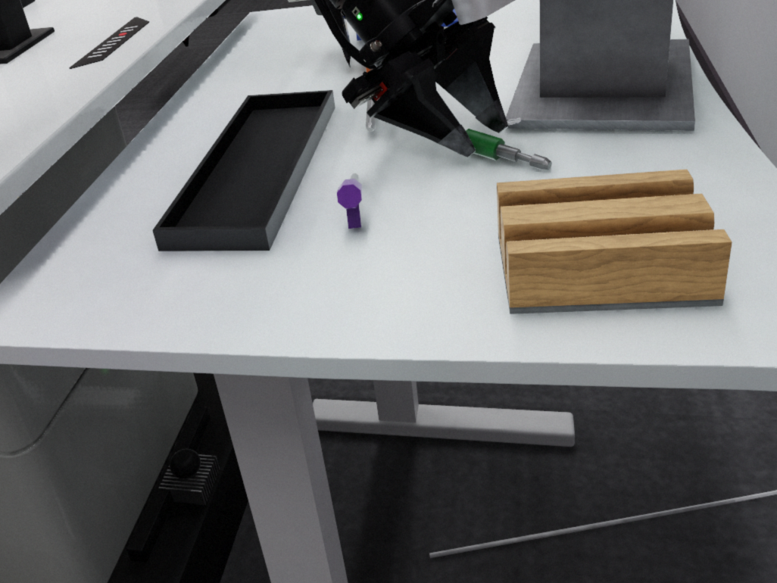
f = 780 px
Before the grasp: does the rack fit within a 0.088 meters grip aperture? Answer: no
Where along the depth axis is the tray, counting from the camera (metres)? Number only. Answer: 0.691
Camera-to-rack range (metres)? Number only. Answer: 0.410
